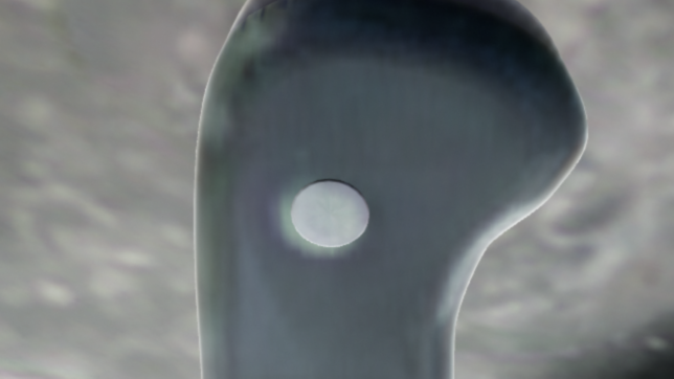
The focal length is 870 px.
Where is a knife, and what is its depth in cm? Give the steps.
Location: (414, 162)
Endpoints: (195, 165), (575, 165)
Size in the image = 575 - 195 = 380 px
True size ≈ 3.1 cm
Distance from the camera = focal length · true size / size in the image = 870 · 3.1 / 380 = 7.1 cm
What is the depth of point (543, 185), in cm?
7.0
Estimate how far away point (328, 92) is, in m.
0.07
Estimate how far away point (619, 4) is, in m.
0.15
